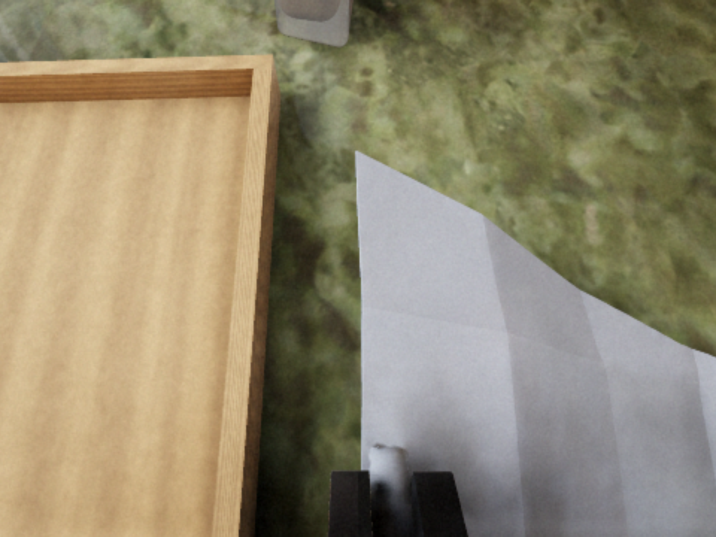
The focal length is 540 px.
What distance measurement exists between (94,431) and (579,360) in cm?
16.5

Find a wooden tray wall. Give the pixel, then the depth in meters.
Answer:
(251, 225), 0.200 meters

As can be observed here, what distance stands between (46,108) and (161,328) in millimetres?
130

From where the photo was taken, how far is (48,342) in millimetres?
200

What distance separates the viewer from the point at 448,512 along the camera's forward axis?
3.78 inches

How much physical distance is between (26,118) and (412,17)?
0.641 ft

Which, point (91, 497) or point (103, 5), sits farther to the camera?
point (103, 5)

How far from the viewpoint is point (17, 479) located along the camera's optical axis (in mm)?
179

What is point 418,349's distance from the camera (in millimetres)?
139

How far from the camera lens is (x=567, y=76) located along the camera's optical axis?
26.1 centimetres

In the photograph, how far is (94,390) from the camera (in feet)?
0.63

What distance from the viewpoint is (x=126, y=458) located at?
182 millimetres

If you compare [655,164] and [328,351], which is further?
[655,164]

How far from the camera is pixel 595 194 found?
23.3 centimetres

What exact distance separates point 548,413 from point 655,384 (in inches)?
2.17

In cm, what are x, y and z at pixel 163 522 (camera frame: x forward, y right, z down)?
(17.3, -6.4, 8.3)

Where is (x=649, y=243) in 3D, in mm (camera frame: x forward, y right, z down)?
(223, 119, -10)
